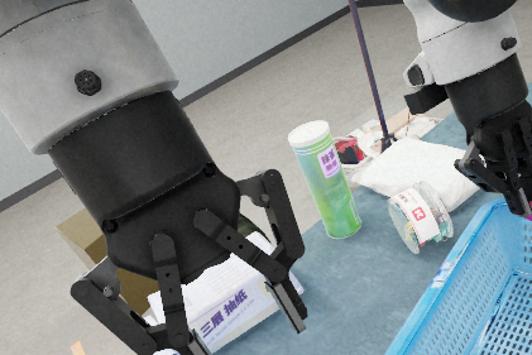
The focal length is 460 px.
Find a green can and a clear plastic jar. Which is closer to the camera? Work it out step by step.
Green can: pixel (345, 217), depth ≈ 80.4 cm
Clear plastic jar: pixel (434, 225), depth ≈ 67.6 cm
Compare the depths: 67.6 < 80.4
Closer: clear plastic jar
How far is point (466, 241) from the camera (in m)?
0.571
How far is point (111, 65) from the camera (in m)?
0.222
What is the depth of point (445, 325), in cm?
52.9
